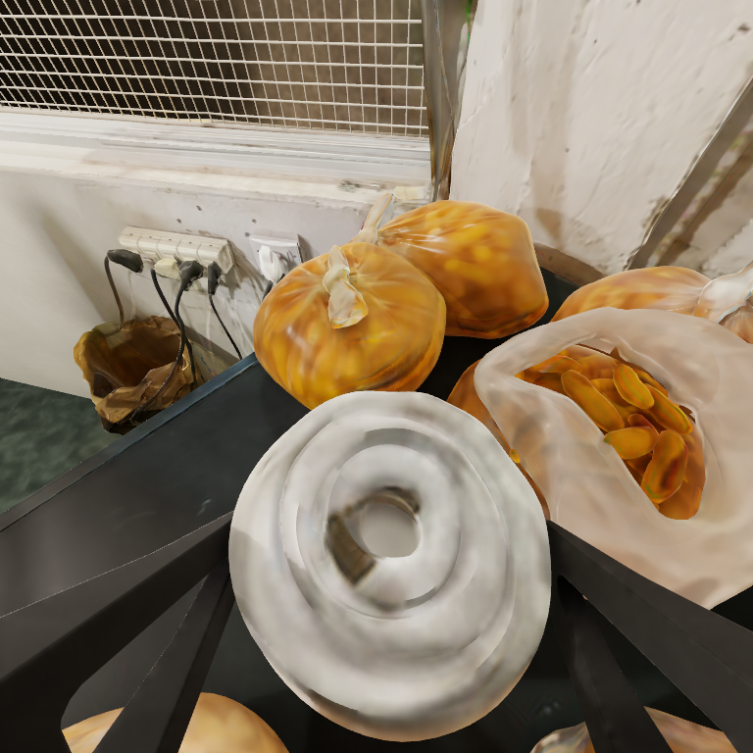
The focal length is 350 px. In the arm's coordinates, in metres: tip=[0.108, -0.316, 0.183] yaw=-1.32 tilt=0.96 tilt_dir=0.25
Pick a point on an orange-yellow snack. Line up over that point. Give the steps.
Orange-yellow snack: at (670, 457)
Where the gripper would land: (389, 584)
Error right in the image ≈ 0.135 m
Error up in the image ≈ 0.050 m
Image right, in the arm's axes = (cos(yaw), sin(yaw)) = (cos(-1.32), sin(-1.32)) = (0.248, -0.969)
Image up, in the arm's axes = (-sin(yaw), cos(yaw)) = (0.969, 0.248)
Move = error right * image right + error up * image up = 0.135 * (0.248, -0.969) + 0.050 * (0.969, 0.248) = (0.082, -0.118) m
Goal = tip + move = (0.108, -0.316) + (0.082, -0.118) = (0.190, -0.434) m
Length of the move = sqrt(0.082^2 + (-0.118)^2) = 0.144 m
Lined up to begin with (within 0.02 m)? 0.144 >= 0.02, so no
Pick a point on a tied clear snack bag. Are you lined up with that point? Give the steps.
Tied clear snack bag: at (471, 246)
Where the gripper would land: (389, 584)
Error right in the image ≈ 0.059 m
Error up in the image ≈ 0.235 m
Image right, in the arm's axes = (cos(yaw), sin(yaw)) = (cos(-1.32), sin(-1.32)) = (0.248, -0.969)
Image up, in the arm's axes = (-sin(yaw), cos(yaw)) = (0.969, 0.248)
Move = error right * image right + error up * image up = 0.059 * (0.248, -0.969) + 0.235 * (0.969, 0.248) = (0.242, 0.001) m
Goal = tip + move = (0.108, -0.316) + (0.242, 0.001) = (0.350, -0.315) m
Length of the move = sqrt(0.242^2 + 0.001^2) = 0.242 m
Lined up (within 0.02 m)? 0.242 >= 0.02, so no
